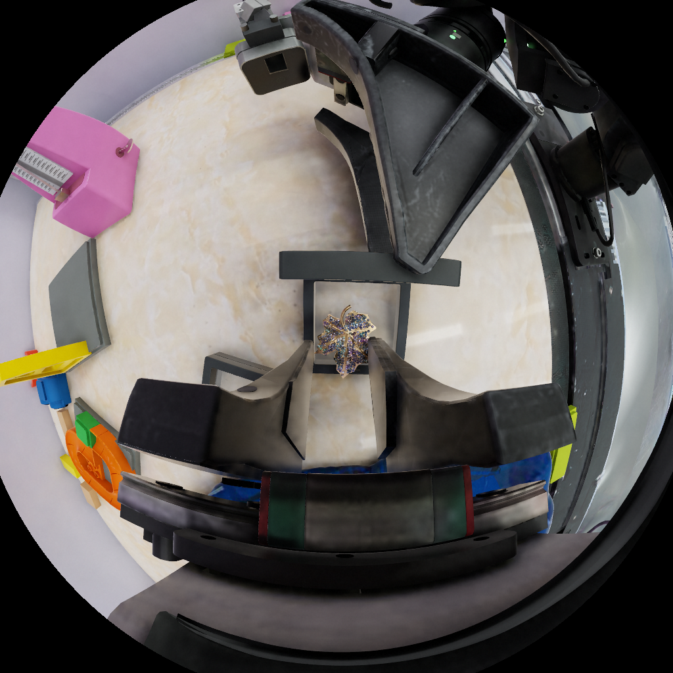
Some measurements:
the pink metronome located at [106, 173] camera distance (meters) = 0.127
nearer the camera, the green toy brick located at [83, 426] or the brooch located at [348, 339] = brooch
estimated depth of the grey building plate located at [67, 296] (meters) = 0.172
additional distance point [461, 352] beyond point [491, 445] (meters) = 0.150
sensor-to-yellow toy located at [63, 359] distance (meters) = 0.145
